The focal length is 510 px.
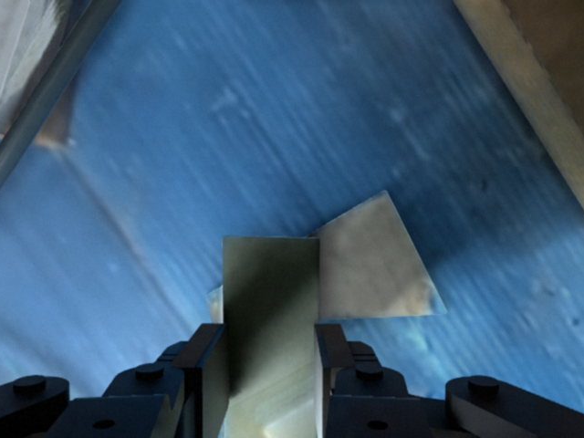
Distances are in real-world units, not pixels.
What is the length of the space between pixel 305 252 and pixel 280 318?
1.8 centimetres

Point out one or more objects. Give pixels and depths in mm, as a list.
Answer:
- flat trapezoid (391, 265): 159 mm

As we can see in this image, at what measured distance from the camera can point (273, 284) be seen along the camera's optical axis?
0.133 m

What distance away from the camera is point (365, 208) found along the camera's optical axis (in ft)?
0.520

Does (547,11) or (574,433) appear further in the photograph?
(547,11)

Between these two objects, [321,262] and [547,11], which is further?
[321,262]

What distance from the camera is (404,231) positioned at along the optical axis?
15.9 cm

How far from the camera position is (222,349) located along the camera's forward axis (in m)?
0.123

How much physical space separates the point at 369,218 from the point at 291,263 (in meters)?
0.037

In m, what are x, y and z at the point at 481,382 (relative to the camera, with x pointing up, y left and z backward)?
(-0.027, -0.031, -0.083)

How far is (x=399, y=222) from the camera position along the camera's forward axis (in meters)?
0.159

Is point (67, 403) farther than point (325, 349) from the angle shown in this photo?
No

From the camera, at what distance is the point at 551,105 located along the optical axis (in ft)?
0.462

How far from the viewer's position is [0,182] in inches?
5.47

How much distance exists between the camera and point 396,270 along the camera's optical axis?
159mm

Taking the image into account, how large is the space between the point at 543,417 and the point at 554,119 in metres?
0.098

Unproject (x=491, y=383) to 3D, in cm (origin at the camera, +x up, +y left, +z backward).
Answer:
(-2.7, -3.2, -8.3)

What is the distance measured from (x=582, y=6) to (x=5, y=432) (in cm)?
15.7
